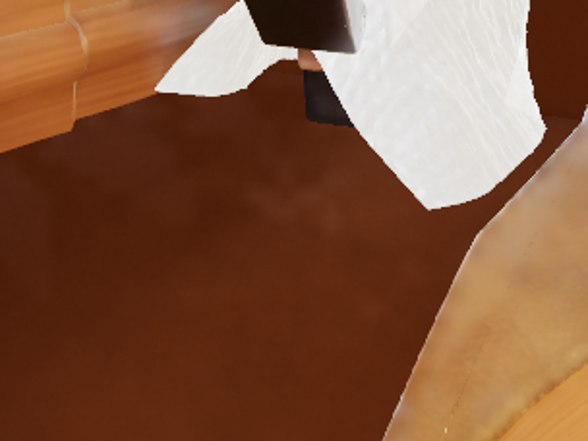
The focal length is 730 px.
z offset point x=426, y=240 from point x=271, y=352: 6 cm
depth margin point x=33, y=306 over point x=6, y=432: 6 cm
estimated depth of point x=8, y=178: 40 cm
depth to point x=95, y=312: 29 cm
